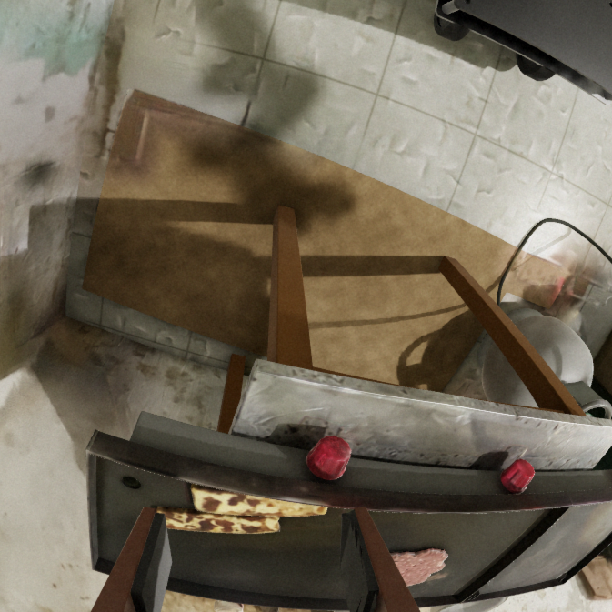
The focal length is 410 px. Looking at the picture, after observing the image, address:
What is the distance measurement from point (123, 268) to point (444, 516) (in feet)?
3.371

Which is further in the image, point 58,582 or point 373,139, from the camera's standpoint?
point 373,139

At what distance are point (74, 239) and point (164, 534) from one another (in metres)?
1.154

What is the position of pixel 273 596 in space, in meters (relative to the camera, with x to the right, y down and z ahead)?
(-0.032, 0.430, 0.500)

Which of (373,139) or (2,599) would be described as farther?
(373,139)

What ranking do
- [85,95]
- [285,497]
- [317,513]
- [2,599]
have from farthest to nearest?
1. [85,95]
2. [2,599]
3. [317,513]
4. [285,497]

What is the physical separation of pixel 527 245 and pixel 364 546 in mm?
1263

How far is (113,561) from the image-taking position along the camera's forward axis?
0.457 metres

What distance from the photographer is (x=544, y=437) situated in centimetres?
48.0

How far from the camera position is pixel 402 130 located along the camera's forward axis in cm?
96.2

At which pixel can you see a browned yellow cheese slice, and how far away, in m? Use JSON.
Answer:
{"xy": [186, 518], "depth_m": 0.388}

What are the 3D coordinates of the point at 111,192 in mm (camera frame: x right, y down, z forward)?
(-523, -301, 986)

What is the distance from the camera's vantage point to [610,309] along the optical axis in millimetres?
1304

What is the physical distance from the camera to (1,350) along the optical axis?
78.7cm

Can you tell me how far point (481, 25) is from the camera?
59.1 cm

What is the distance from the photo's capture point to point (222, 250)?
1.092 meters

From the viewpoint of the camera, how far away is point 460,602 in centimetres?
55.4

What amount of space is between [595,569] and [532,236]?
1116 mm
